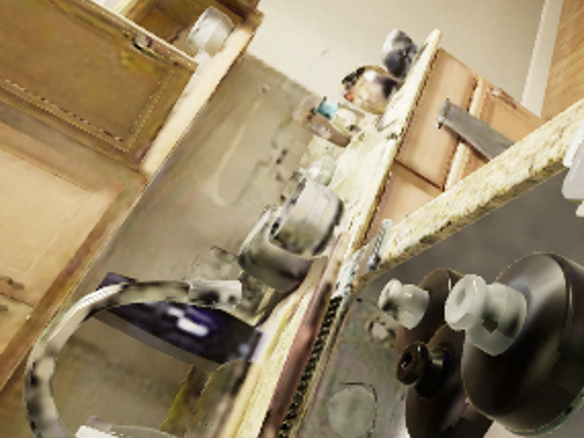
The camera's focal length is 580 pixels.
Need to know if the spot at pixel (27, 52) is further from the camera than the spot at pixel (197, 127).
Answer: nope
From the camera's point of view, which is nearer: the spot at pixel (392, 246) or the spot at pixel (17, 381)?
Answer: spot at pixel (392, 246)
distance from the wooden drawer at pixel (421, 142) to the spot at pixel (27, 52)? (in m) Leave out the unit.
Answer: 0.97
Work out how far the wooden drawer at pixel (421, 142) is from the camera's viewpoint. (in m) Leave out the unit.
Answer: 1.64
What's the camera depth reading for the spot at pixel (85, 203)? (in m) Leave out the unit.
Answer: 1.63
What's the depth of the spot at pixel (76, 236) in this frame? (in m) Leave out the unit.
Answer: 1.60
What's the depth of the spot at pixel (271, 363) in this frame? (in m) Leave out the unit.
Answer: 1.51
